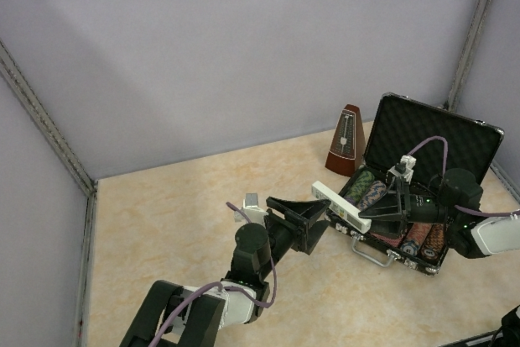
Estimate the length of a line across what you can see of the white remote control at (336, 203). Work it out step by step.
Actual size ~ 15.0 cm
Endpoints: (311, 184), (369, 228)
Apparent size = sqrt((369 - 311)**2 + (228 - 184)**2) = 73 px
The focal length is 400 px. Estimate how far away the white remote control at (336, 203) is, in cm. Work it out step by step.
Depth = focal length * actual size / apparent size = 400 * 15.0 / 73 = 82.2 cm
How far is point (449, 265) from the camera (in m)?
0.935
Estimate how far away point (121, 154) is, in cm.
119.7
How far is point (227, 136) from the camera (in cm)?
124.6
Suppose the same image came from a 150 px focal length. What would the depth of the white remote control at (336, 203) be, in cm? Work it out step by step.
Depth = focal length * actual size / apparent size = 150 * 15.0 / 73 = 30.8 cm
